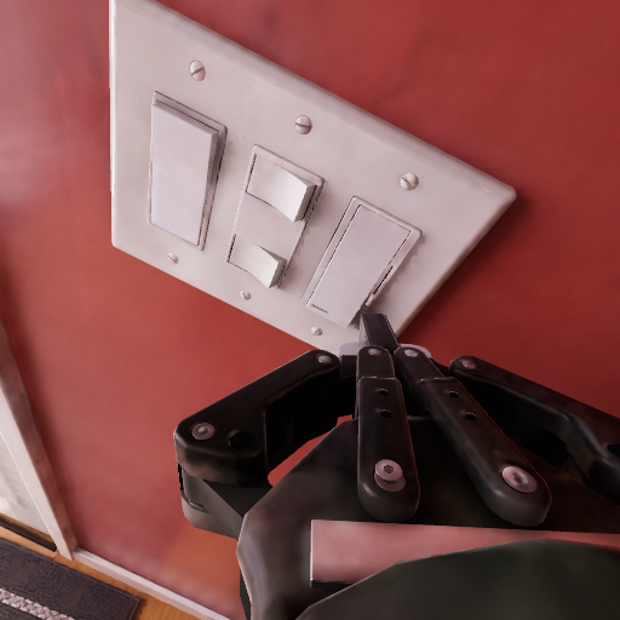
Relative to the gripper's fingertips, the light switch at [361, 262] is positioned 1 centimeter left, 3 centimeters up and 1 centimeter forward.
Relative to the fingertips, the closer of pixel [95, 445] and pixel [151, 240] is pixel [151, 240].
In my own camera frame, to point at pixel [18, 162] I have to go up.
